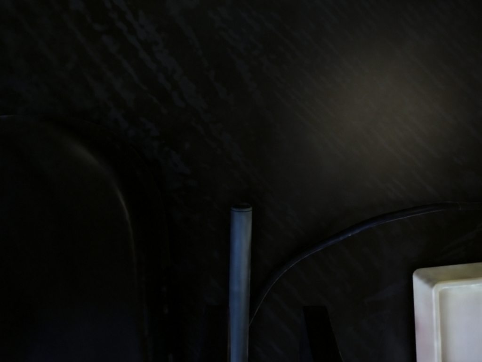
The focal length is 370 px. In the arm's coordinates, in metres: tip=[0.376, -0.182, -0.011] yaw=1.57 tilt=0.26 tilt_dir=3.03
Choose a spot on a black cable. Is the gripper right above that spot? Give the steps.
Black cable: pixel (342, 235)
Spot straight below the gripper: (251, 262)
Gap right in the picture ≈ 0.039 m
Gap up in the picture ≈ 0.016 m
Picture right, in the arm's axes = (cos(yaw), sin(yaw)) = (cos(1.57), sin(1.57)) = (0.001, 1.000)
Picture up, in the arm's axes = (-sin(yaw), cos(yaw)) = (-1.000, 0.001)
Move = gap right × picture right + gap up × picture up = 0.039 × (0.001, 1.000) + 0.016 × (-1.000, 0.001) = (-0.016, 0.039) m
Target = tip + move = (0.376, -0.182) + (-0.016, 0.039) = (0.360, -0.143) m
Length of the move = √((-0.016)² + 0.039²) = 0.042 m
Lined up (within 0.02 m)? 0.042 ≥ 0.02, so no
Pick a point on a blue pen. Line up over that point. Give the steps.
Blue pen: pixel (239, 347)
Spot straight below the gripper: (251, 262)
Gap right in the picture ≈ -0.006 m
Gap up in the picture ≈ -0.034 m
Picture right, in the arm's axes = (cos(yaw), sin(yaw)) = (cos(1.57), sin(1.57)) = (0.001, 1.000)
Picture up, in the arm's axes = (-sin(yaw), cos(yaw)) = (-1.000, 0.001)
Move = gap right × picture right + gap up × picture up = -0.006 × (0.001, 1.000) + (-0.034) × (-1.000, 0.001) = (0.034, -0.006) m
Target = tip + move = (0.376, -0.182) + (0.034, -0.006) = (0.410, -0.188) m
Length of the move = √(0.034² + (-0.006)²) = 0.035 m
Lined up before moving (within 0.02 m)? 0.035 ≥ 0.02, so no
